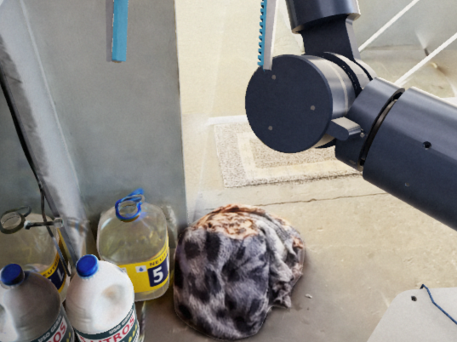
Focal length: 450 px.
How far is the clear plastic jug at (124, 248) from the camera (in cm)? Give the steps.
True span ≈ 18.1 cm
Edges: (97, 251), (168, 245)
Span in the image = sqrt((168 - 97)^2 + (251 - 245)^2) = 71 px
Distance from the camera = focal length * true span / span in the image = 450 * 18.1 / 71 = 114.7 cm
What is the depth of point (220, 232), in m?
1.29
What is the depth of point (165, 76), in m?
1.02
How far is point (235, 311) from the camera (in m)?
1.23
